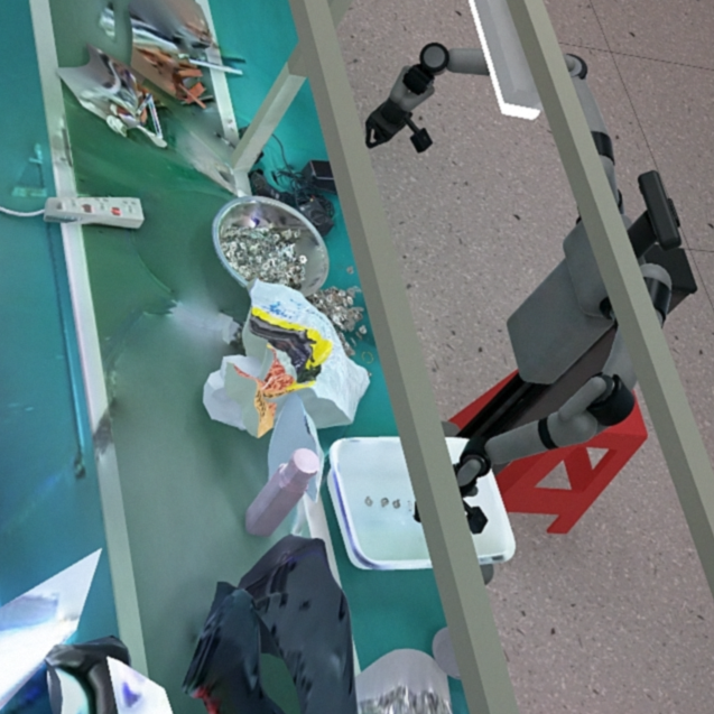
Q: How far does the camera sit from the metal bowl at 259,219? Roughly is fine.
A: 3.5 m.
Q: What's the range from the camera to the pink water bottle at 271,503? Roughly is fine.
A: 3.0 m.
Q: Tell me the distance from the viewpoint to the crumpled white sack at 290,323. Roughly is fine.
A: 3.2 m.
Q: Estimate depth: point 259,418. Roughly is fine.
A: 3.0 m.
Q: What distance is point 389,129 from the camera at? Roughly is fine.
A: 3.4 m.
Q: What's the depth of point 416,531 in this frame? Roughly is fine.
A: 3.2 m.
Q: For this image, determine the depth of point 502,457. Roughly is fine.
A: 3.0 m.
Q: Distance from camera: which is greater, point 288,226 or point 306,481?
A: Point 288,226.
